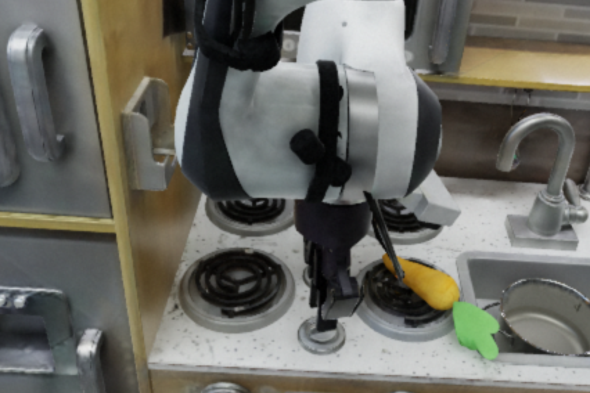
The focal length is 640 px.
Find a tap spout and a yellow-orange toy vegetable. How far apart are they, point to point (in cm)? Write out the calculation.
Tap spout: at (517, 133), depth ~ 78.0 cm
Yellow-orange toy vegetable: at (432, 285), depth ~ 71.5 cm
Offset across the image ~ 20.7 cm
Depth offset = 78.0 - 71.5 = 6.5 cm
Distance = sqrt(offset across the image**2 + depth offset**2) = sqrt(20.7**2 + 6.5**2) = 21.7 cm
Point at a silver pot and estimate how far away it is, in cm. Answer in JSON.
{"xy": [565, 331], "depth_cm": 83.5}
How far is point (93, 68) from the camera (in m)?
0.47
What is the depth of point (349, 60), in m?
0.44
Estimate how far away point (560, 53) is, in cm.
81.7
